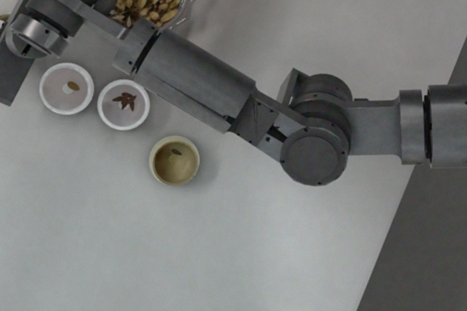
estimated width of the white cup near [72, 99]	3.0 inches
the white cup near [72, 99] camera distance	39.1 inches
